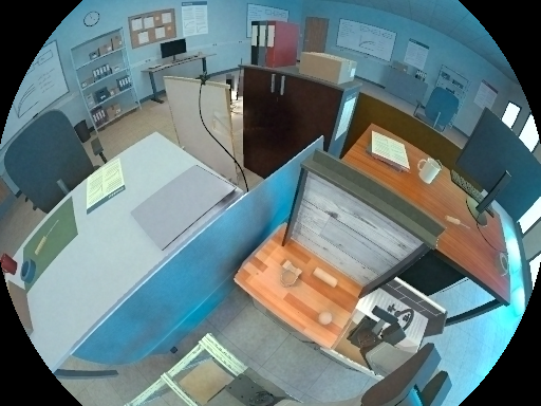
Prompt: In this picture, how far from the camera is the thin grey slab at pixel (x=166, y=209)? Use cm. Just the number.
Response: 53.3

Prompt: How far away does the pale wooden cylinder at pixel (x=330, y=280) sit from the point where this was shot? Use cm. Just the number.
Response: 56.9

Prompt: Which is further into the scene, the spot at (x=394, y=209) or the spot at (x=468, y=168)?
Response: spot at (x=468, y=168)

Prompt: does the camera sit more than 200 centimeters from the spot at (x=258, y=224)
Response: nope

Prompt: What's the depth to the spot at (x=312, y=329)? Use cm. Just the number.
Response: 49.0

